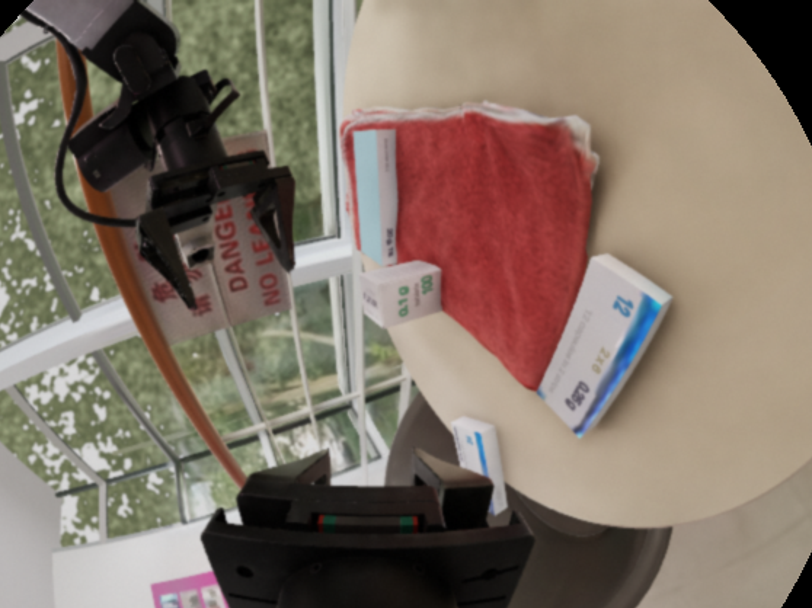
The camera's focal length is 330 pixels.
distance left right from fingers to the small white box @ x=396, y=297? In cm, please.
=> 2.2 centimetres to the right
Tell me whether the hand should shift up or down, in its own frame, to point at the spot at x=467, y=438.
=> down
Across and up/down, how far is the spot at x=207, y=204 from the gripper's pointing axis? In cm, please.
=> 13.7 centimetres to the left; 16.9 centimetres up
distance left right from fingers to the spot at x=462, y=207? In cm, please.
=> 7.2 centimetres to the right
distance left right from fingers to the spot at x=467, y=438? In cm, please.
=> 10.4 centimetres to the right
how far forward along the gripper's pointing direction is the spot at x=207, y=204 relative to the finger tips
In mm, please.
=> 93 millimetres
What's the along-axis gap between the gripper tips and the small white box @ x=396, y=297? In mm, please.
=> 123 millimetres
